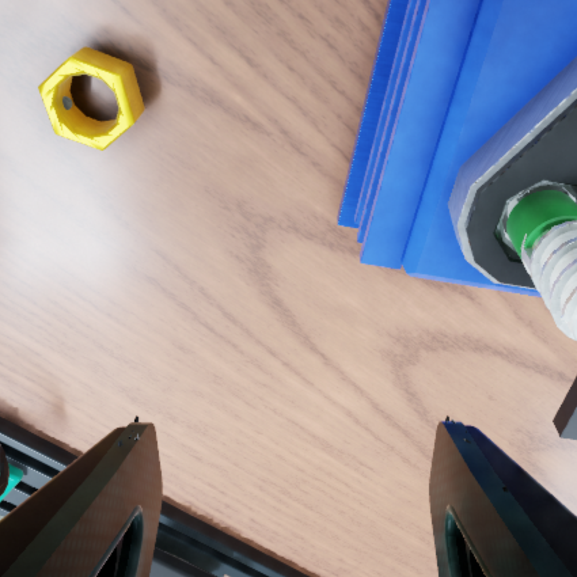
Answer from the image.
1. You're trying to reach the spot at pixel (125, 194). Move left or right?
left
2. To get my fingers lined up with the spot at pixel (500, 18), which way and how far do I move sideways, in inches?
right 2.0 inches
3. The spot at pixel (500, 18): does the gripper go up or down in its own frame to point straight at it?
up
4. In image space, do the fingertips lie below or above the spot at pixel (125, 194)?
below
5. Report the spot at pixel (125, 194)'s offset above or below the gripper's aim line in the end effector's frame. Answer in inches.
down 0.9 inches
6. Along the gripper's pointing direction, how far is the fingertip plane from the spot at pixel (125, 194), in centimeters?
approximately 16.3 centimeters
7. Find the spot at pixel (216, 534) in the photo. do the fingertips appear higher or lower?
higher
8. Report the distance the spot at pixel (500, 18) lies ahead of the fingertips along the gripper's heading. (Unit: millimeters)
approximately 101 millimeters
